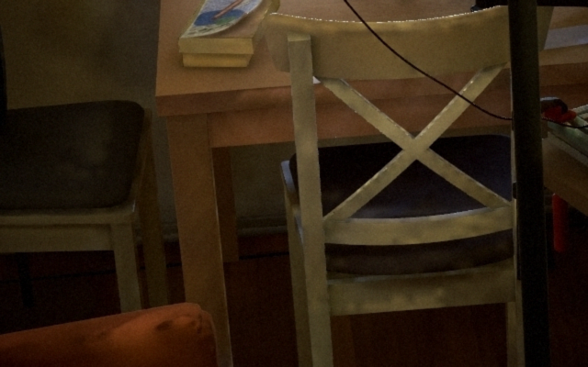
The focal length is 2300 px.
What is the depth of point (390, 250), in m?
3.580
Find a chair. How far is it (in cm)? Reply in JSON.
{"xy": [66, 205], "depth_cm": 384.9}
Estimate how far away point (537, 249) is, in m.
2.677
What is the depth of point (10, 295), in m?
4.531
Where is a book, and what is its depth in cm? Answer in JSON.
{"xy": [233, 59], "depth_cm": 360.3}
